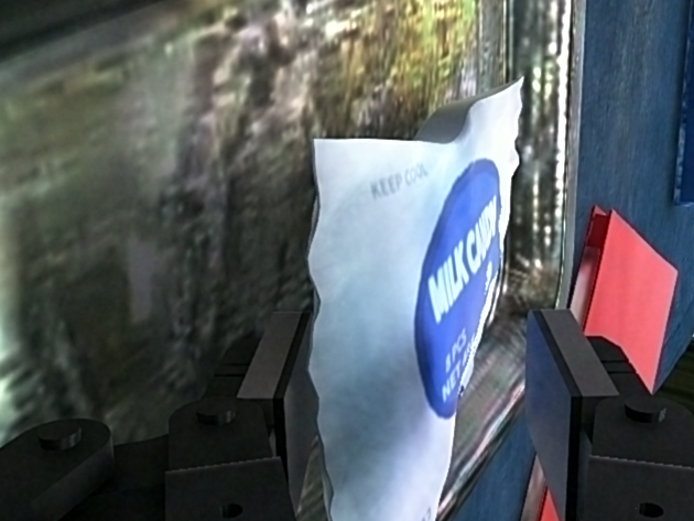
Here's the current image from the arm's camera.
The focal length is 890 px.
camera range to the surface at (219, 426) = 0.11 metres
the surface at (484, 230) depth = 0.19 metres
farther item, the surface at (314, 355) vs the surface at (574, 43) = the surface at (574, 43)
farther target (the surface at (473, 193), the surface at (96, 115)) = the surface at (473, 193)
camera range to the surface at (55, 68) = 0.13 metres
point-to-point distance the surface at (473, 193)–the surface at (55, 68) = 0.09 metres
